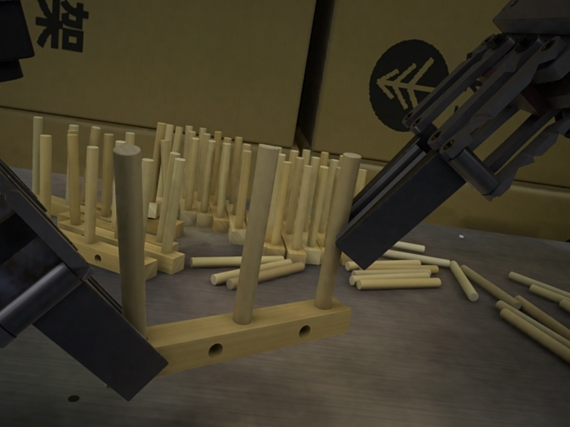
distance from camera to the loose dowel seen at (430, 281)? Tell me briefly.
It's roughly 49.6cm from the lens.
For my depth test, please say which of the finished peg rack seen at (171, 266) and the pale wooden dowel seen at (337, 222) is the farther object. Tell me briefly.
The finished peg rack is farther.
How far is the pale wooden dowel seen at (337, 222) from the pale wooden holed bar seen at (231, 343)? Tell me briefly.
roughly 8.0cm
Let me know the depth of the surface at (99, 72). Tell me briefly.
74.0cm, roughly.
